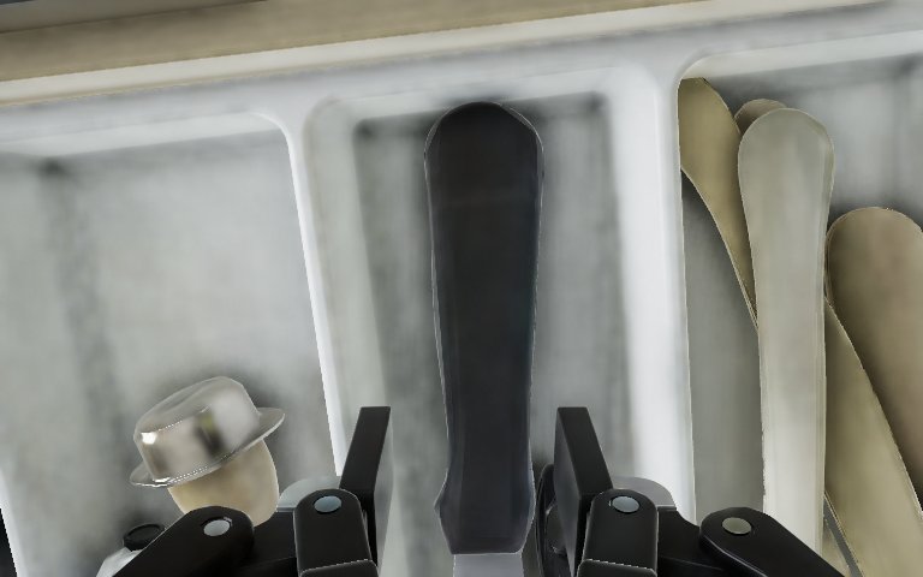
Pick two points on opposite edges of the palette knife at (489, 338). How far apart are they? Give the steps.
Physical size ≈ 2.9 cm
Edges: (436, 338), (534, 338)
Size in the image = 534 - 436 = 98 px
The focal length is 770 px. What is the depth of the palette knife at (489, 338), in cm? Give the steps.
Distance = focal length × physical size / size in the image = 770 × 2.9 / 98 = 22.8 cm
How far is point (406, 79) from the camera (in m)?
0.192
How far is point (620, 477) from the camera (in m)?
0.157
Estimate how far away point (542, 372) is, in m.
0.253
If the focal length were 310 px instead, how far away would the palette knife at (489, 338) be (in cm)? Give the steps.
Distance = focal length × physical size / size in the image = 310 × 2.9 / 98 = 9.2 cm
